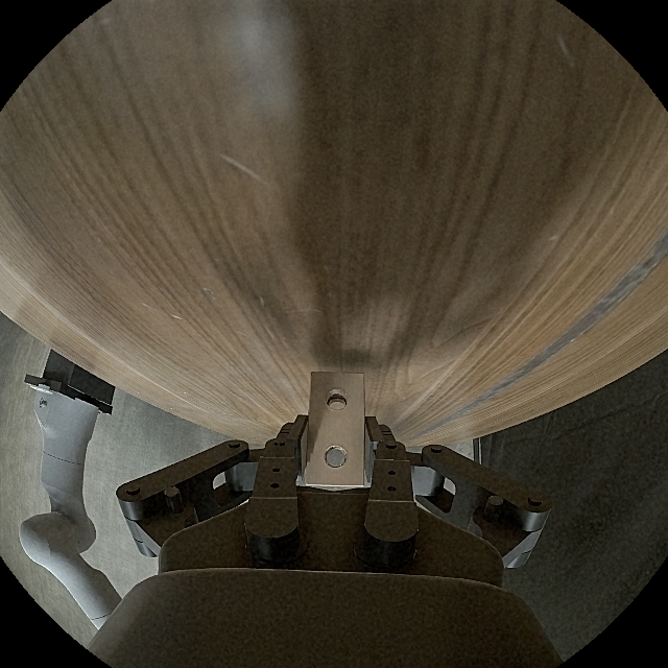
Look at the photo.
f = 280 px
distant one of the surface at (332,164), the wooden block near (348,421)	the wooden block near (348,421)
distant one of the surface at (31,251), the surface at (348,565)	the surface at (31,251)
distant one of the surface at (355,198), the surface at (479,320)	the surface at (479,320)
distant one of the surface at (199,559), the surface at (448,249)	the surface at (448,249)
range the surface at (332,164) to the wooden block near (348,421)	0.117 meters
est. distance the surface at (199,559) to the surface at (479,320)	0.147 meters
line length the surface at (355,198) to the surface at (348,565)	0.092 meters
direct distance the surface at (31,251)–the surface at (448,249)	0.189 meters
